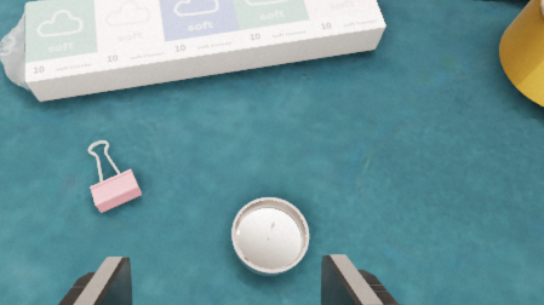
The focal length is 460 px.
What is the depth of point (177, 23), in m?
0.359
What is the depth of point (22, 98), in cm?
37.0
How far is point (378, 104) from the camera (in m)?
0.359
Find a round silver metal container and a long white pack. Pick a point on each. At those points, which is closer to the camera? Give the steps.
Round silver metal container: pixel (278, 226), depth ≈ 31.5 cm
Long white pack: pixel (101, 29), depth ≈ 35.9 cm
Compare the depths: 31.5 < 35.9
Closer: round silver metal container
